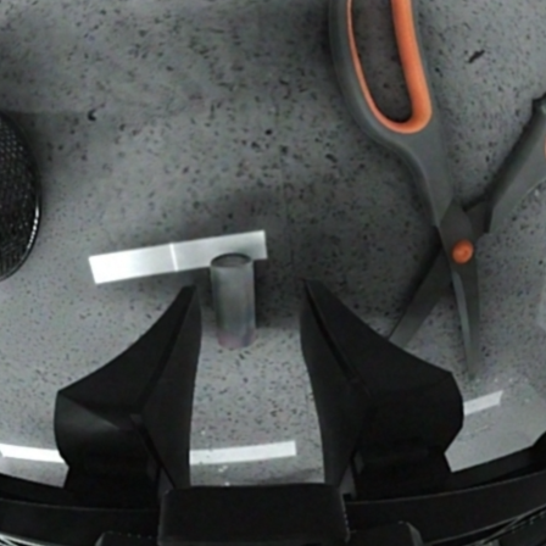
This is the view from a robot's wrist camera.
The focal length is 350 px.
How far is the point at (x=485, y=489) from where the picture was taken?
4.5 cm

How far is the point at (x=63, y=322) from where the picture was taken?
13.6 cm

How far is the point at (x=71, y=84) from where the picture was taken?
10.3 cm

